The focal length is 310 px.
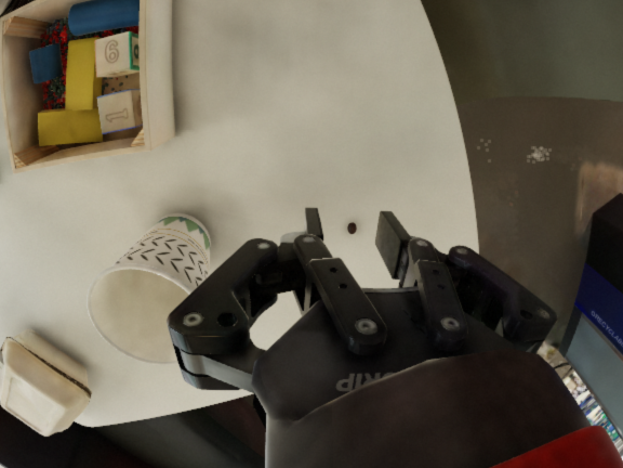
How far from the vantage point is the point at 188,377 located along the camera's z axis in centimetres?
8.4

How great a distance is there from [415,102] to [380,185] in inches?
3.34

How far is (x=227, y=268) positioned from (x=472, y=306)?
108 mm

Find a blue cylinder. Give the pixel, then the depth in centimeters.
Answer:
[115, 8], 14.5 centimeters

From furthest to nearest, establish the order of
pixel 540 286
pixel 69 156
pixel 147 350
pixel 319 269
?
pixel 540 286
pixel 147 350
pixel 69 156
pixel 319 269

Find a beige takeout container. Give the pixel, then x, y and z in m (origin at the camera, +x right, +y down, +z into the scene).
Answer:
(37, 385), at (-0.350, 0.191, 0.247)

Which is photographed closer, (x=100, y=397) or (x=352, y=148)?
(x=352, y=148)

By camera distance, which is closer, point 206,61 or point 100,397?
point 206,61

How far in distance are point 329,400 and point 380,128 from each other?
0.785 feet

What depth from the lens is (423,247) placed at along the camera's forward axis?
127 millimetres

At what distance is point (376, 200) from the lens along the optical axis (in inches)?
11.27

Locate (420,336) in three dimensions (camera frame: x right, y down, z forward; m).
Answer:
(0.032, 0.029, 0.083)

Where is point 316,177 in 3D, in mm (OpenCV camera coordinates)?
(4, -50, 267)

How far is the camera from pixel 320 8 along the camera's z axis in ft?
0.664

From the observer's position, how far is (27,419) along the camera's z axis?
282mm

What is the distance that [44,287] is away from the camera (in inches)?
10.56

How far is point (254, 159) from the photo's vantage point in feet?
0.827

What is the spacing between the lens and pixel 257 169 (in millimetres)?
256

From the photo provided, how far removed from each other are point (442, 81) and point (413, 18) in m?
0.063
